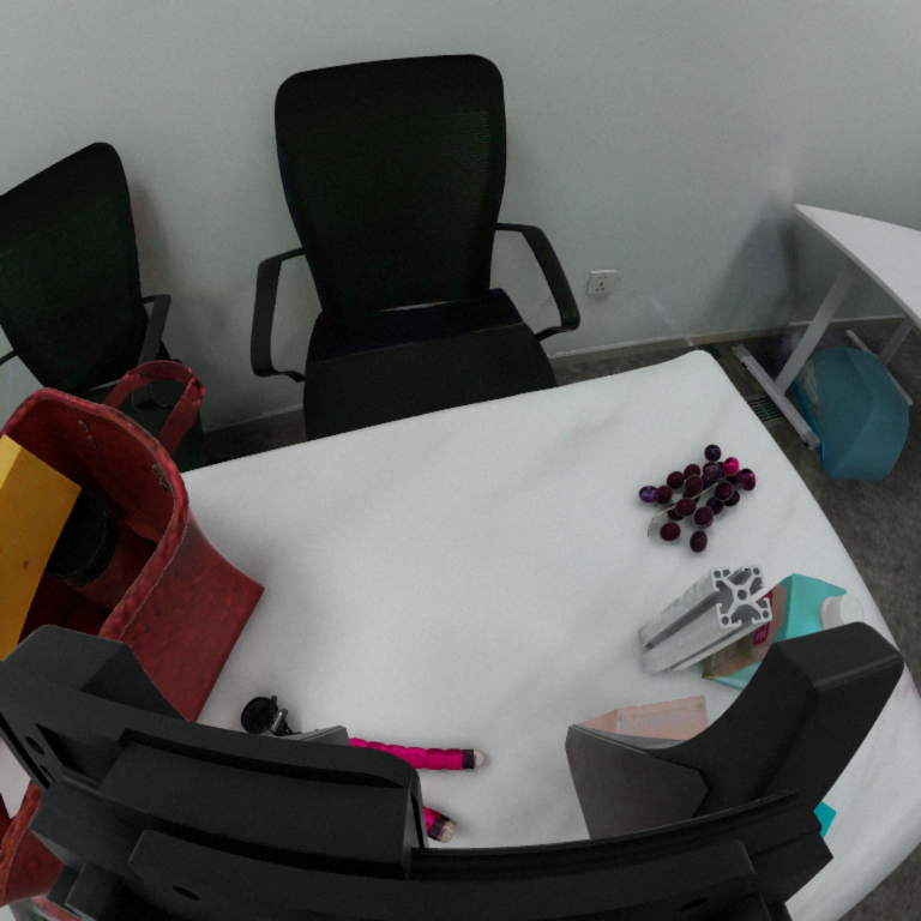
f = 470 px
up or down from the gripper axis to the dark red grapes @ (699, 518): down
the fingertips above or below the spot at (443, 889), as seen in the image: above
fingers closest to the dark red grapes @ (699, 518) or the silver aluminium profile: silver aluminium profile
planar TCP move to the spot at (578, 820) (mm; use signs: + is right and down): 89, 204
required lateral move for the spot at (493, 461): right
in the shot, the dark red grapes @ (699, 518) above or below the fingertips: above
